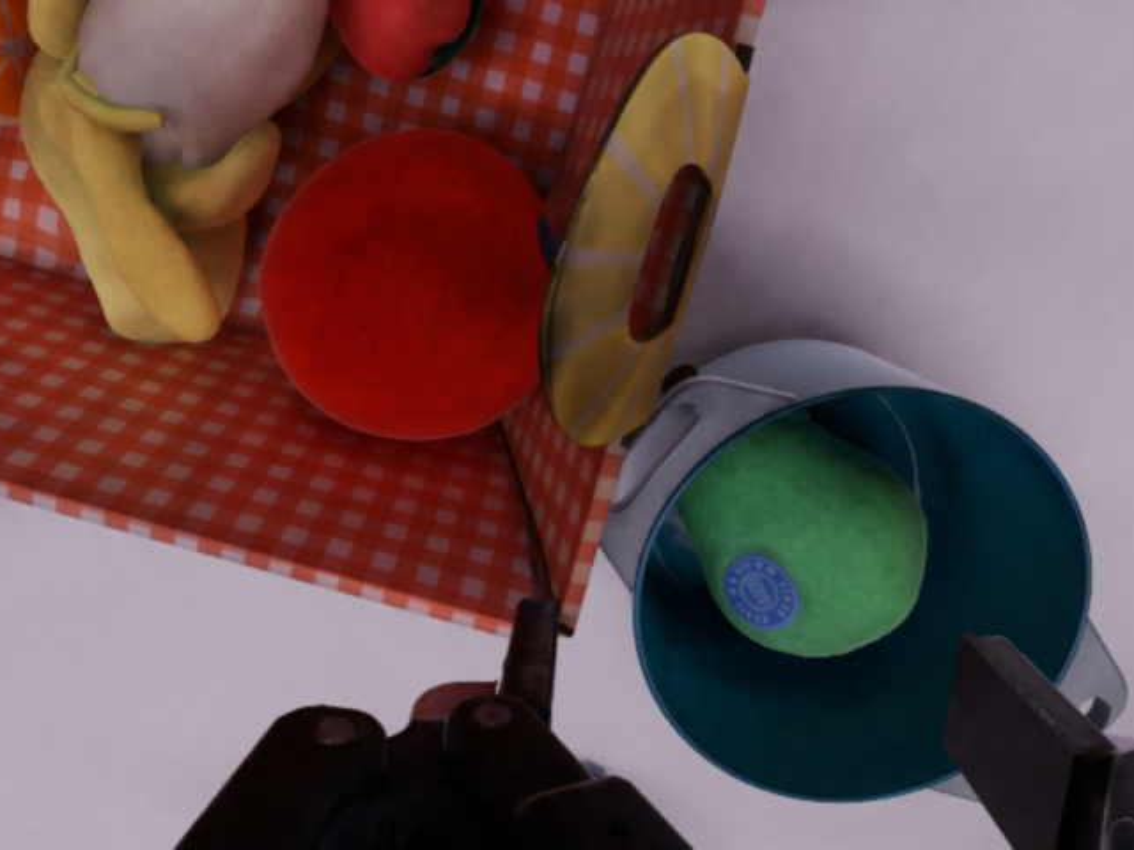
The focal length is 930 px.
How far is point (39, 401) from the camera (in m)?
0.23
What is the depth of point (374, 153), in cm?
22.4
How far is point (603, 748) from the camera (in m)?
0.34
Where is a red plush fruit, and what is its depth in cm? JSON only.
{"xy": [413, 255], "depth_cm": 21.0}
